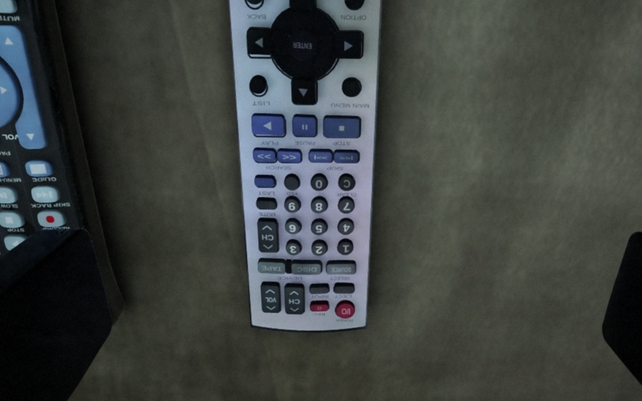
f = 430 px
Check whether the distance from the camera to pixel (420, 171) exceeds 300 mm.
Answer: no
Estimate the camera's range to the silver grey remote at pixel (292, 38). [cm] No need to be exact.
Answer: Around 14 cm.
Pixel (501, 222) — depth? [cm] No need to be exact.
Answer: About 18 cm.
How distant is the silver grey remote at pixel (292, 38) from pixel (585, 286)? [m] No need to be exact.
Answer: roughly 0.17 m
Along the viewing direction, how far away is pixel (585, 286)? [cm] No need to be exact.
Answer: Roughly 19 cm.
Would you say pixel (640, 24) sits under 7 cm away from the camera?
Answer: no
